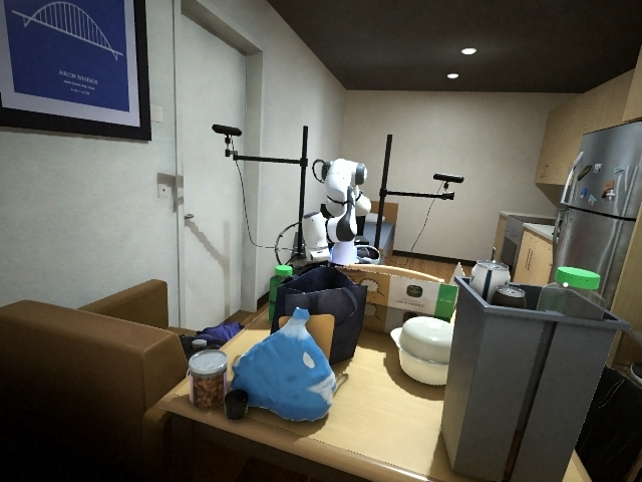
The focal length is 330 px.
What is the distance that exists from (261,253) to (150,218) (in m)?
1.354

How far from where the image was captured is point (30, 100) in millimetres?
1096

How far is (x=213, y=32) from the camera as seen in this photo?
213.8 cm

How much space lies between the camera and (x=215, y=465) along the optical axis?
111.2 centimetres

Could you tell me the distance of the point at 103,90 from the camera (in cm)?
133.3

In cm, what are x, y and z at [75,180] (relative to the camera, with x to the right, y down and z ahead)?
(-95.2, -23.6, 128.5)

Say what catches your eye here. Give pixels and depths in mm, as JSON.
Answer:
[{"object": "small black container", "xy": [240, 402], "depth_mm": 708}, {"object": "blue bag", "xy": [283, 375], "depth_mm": 712}, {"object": "gray tall bin", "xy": [541, 368], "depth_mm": 560}, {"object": "white lidded dish", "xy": [425, 334], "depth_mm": 882}, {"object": "snack jar", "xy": [214, 362], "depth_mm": 750}]

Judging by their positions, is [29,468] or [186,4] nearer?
[29,468]

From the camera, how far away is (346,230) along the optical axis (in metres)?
1.234

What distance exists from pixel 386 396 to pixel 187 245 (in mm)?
1737

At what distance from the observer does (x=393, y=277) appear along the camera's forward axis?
1063 millimetres

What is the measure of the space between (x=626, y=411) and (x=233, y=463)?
1219mm

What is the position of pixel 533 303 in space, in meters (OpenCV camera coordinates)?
(0.426, 0.126, 0.665)

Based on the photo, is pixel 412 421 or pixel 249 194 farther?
pixel 249 194

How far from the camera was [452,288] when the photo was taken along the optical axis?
1.014 metres

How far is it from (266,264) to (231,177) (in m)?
0.915

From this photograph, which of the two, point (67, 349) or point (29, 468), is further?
point (29, 468)

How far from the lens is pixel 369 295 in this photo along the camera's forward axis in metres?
1.136
